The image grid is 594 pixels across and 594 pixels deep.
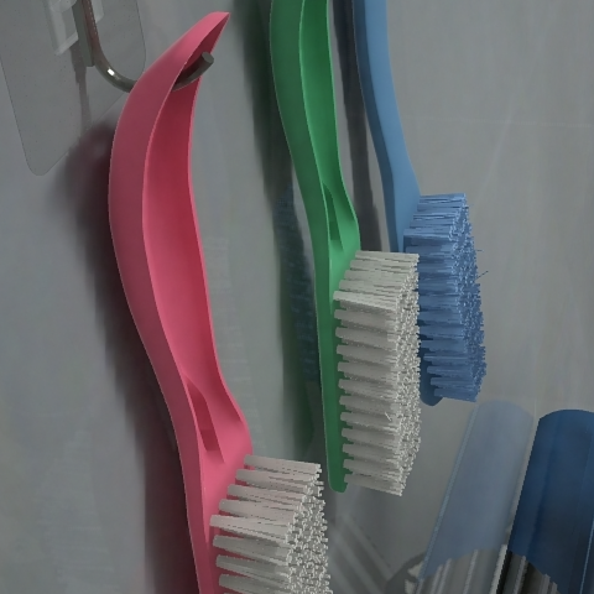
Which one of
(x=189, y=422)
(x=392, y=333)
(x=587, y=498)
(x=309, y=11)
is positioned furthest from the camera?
(x=587, y=498)

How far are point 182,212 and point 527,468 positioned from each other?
75.4cm

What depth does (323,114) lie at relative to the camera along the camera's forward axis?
40.6 cm

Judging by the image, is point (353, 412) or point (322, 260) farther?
point (353, 412)

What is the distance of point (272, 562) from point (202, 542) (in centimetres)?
2.0

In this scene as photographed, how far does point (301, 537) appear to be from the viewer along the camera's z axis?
1.123 feet

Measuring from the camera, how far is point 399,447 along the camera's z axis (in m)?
0.445

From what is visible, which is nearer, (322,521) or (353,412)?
(322,521)

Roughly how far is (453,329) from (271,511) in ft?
0.628

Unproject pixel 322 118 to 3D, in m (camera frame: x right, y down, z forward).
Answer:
(0.008, -0.058, 0.406)

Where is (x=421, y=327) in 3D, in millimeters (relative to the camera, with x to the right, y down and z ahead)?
(51, 12, 515)

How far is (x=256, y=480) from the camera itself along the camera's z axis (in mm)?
347

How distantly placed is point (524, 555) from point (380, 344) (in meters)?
0.562

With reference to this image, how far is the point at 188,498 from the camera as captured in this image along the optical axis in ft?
1.081

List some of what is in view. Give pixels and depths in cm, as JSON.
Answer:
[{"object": "pink scrub brush", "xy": [239, 561], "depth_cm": 34.2}, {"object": "green scrub brush", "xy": [360, 348], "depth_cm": 42.7}]

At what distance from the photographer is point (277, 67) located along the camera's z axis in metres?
0.376

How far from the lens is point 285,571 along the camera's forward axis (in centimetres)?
33.7

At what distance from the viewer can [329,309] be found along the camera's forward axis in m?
0.416
